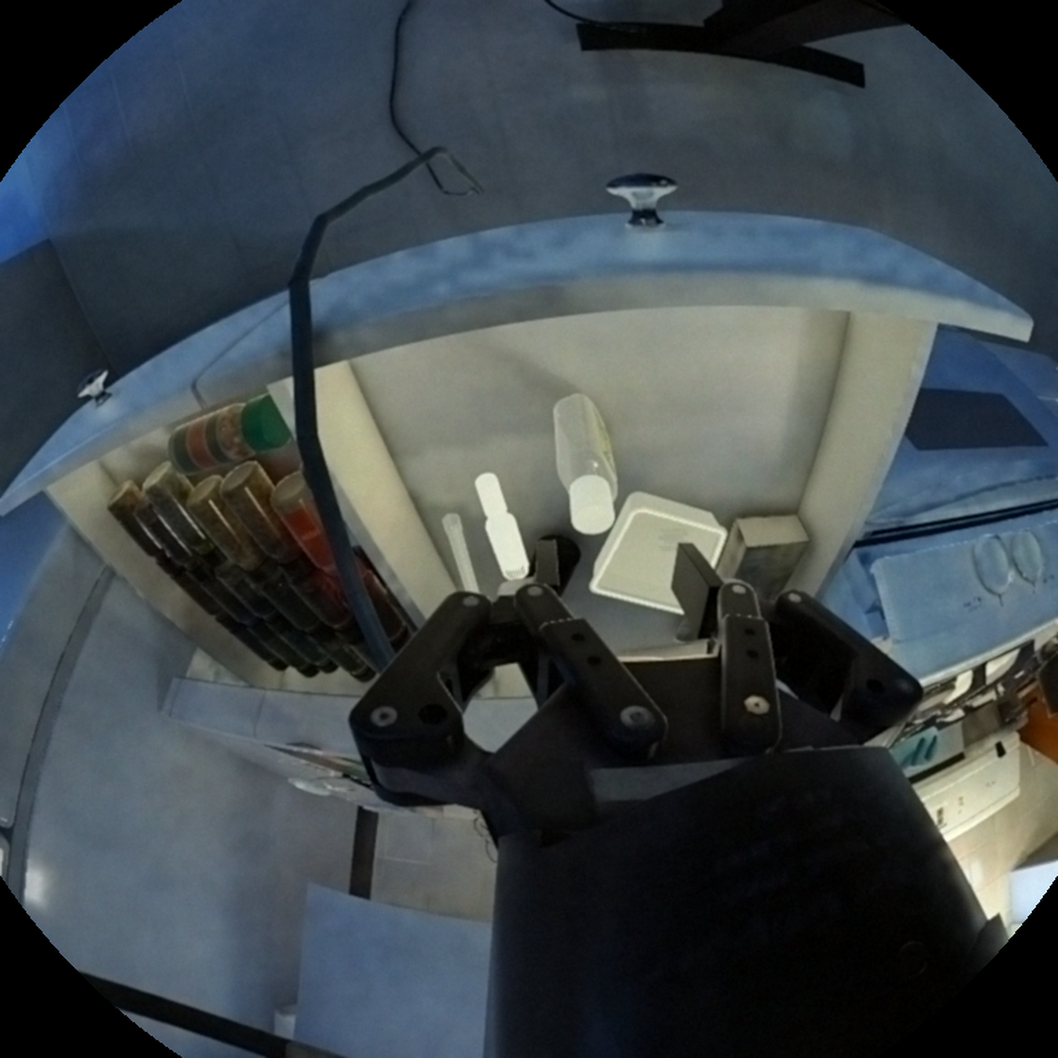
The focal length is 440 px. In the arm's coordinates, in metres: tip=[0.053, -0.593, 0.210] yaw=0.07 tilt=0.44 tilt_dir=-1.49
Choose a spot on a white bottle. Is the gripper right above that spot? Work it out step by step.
White bottle: at (515, 561)
Spot straight below the gripper: (584, 384)
Error right in the picture ≈ -0.047 m
Error up in the picture ≈ -0.146 m
Picture right, in the arm's axes = (cos(yaw), sin(yaw)) = (cos(0.07), sin(0.07)) = (0.998, 0.070)
Picture up, in the arm's axes = (-sin(yaw), cos(yaw)) = (-0.070, 0.998)
Move = error right × picture right + error up × picture up = -0.047 × (0.998, 0.070) + (-0.146) × (-0.070, 0.998) = (-0.037, -0.149) m
New position = tip + move = (0.053, -0.593) + (-0.037, -0.149) = (0.016, -0.742) m
Distance to move = √((-0.037)² + (-0.149)²) = 0.154 m
Lined up (within 0.02 m)? 0.154 ≥ 0.02, so no
